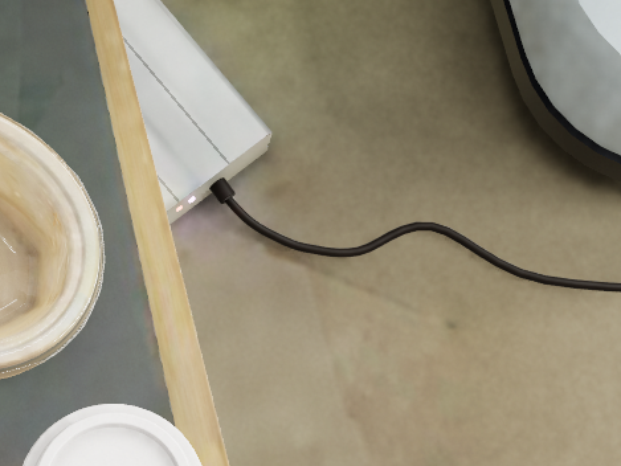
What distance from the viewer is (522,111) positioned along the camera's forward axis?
209.3 centimetres

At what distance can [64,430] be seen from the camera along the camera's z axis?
3.334 ft

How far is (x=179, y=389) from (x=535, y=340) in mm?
854

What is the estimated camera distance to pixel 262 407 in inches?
77.97

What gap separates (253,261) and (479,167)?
241 millimetres

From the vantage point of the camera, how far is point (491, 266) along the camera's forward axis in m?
2.044

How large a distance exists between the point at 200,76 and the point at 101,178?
76.2cm

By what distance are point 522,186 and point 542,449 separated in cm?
25.9

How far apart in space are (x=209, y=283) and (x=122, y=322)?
77.9 cm

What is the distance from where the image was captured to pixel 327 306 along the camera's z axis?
2015mm

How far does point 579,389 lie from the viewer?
201.8 centimetres

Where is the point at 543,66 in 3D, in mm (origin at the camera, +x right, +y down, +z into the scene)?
(214, -152, 1970)

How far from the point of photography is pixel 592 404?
201.6 cm

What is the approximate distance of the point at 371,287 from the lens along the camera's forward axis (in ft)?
6.644

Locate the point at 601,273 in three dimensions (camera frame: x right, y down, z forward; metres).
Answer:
(0.279, 0.039, 2.054)

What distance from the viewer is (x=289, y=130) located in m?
2.061

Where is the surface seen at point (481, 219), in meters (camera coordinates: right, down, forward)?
(0.164, -0.013, 2.057)

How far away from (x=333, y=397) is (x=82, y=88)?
777mm
